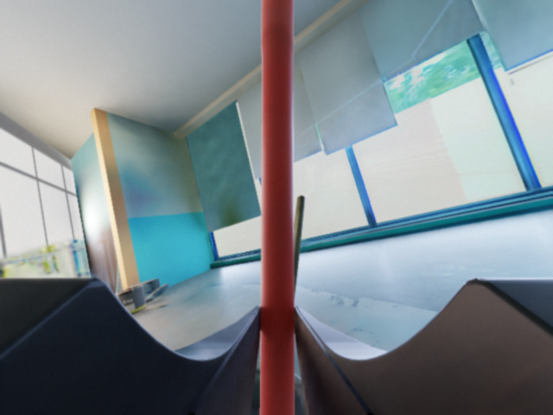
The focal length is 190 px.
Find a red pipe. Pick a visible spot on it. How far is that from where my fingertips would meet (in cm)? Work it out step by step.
Where the fingertips would meet: at (275, 312), depth ≈ 11.5 cm
Red pipe: at (278, 383), depth ≈ 10.4 cm
Ahead = object depth − fingertip depth = 10.4 − 11.5 = -1.1 cm
Right of the fingertips ≈ 0.2 cm
Down from the fingertips ≈ 3.3 cm
Straight-line distance = √(ahead² + right² + down²) = √((-1.1)² + 0.2² + 3.3²) = 3.5 cm
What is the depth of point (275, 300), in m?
0.107
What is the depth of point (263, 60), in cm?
12.0
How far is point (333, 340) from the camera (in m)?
0.057
